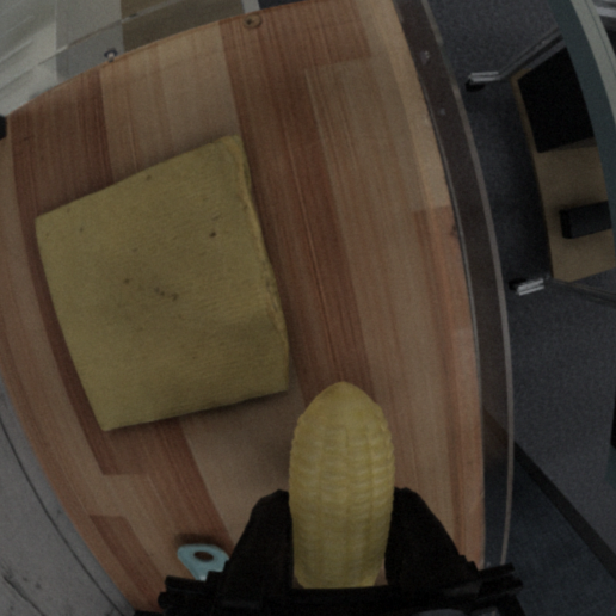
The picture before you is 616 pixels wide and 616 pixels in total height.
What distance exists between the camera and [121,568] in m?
0.19

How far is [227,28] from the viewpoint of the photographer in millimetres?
130

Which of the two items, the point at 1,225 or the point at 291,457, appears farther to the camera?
the point at 1,225

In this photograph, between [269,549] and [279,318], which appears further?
[279,318]

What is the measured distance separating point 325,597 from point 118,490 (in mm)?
147

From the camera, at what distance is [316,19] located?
12.9 centimetres

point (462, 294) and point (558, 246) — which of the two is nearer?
point (462, 294)

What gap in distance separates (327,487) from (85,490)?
17.1 cm

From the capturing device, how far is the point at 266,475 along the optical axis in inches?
6.74

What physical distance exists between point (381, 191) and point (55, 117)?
0.522 feet

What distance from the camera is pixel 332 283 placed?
152mm

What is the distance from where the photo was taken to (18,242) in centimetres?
15.0

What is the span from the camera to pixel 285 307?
6.07 inches

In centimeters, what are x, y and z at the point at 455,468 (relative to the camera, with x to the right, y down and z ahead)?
(7.4, 8.3, 17.0)

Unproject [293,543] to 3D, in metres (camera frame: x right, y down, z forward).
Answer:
(-0.005, 0.077, 0.106)

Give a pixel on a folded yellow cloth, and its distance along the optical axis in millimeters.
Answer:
(168, 273), 146 millimeters

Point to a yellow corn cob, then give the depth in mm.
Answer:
(358, 507), 94 mm

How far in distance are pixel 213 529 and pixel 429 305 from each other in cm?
16.4

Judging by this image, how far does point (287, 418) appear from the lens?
0.540 feet
